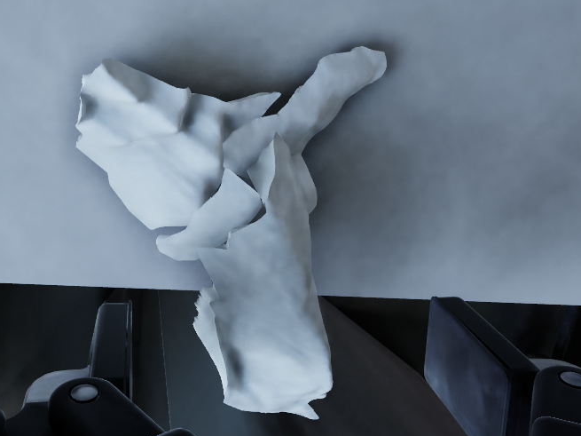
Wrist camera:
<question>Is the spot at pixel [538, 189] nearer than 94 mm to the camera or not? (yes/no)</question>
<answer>no</answer>
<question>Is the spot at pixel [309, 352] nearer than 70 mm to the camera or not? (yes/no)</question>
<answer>no</answer>
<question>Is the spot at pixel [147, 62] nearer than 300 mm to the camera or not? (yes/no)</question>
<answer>yes</answer>
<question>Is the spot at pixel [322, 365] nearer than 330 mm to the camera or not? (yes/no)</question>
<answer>yes</answer>
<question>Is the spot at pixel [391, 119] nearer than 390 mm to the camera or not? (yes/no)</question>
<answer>yes</answer>
